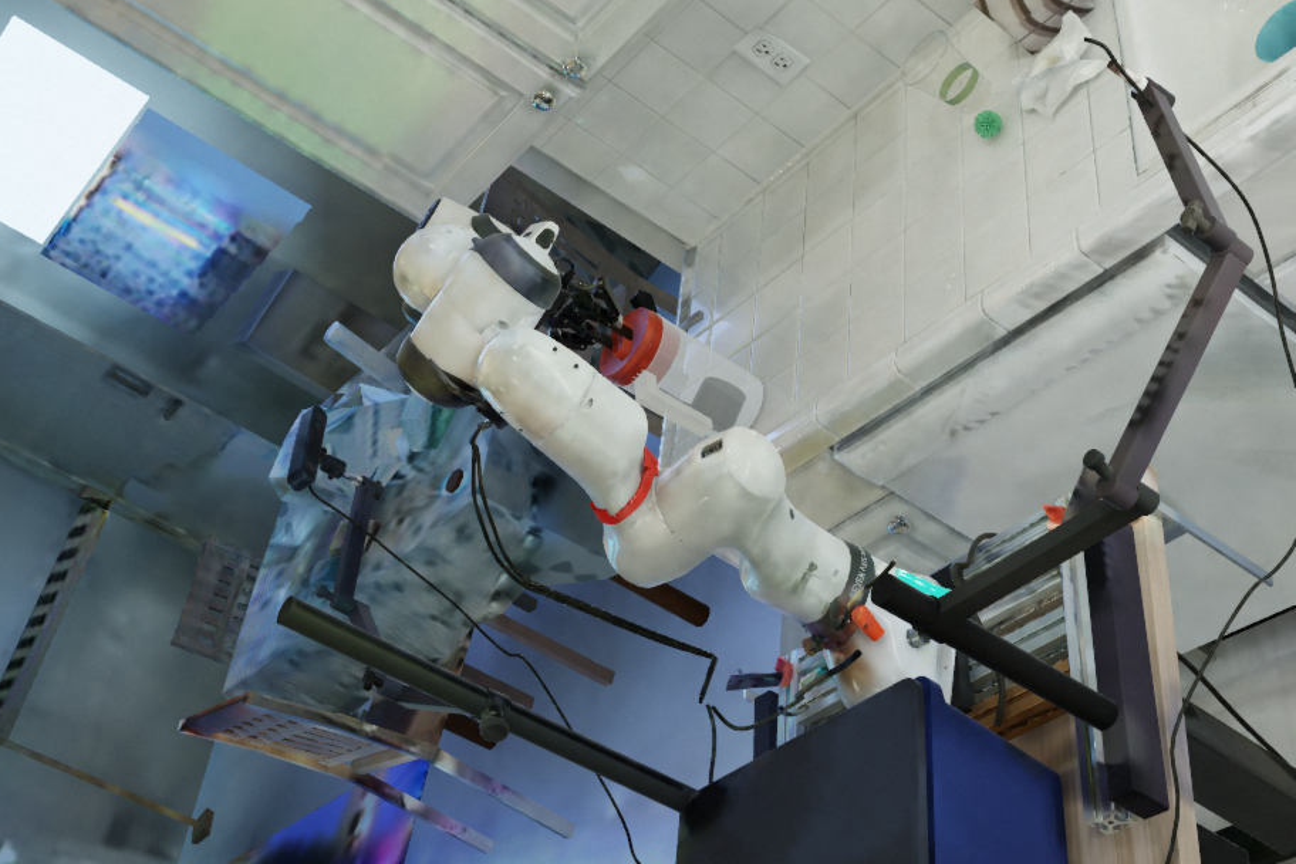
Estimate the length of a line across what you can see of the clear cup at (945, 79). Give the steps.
Actual size ≈ 13.1 cm
Endpoints: (913, 47), (977, 110)
Size in the image = √((977 − 913)² + (110 − 47)²) = 90 px
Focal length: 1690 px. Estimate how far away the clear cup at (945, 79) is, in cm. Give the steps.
Depth = focal length × actual size / size in the image = 1690 × 13.1 / 90 = 246.0 cm
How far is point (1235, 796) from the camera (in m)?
2.314
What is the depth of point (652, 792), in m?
1.958
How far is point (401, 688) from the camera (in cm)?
208.6
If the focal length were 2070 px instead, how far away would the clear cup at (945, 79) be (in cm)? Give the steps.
Depth = focal length × actual size / size in the image = 2070 × 13.1 / 90 = 301.3 cm
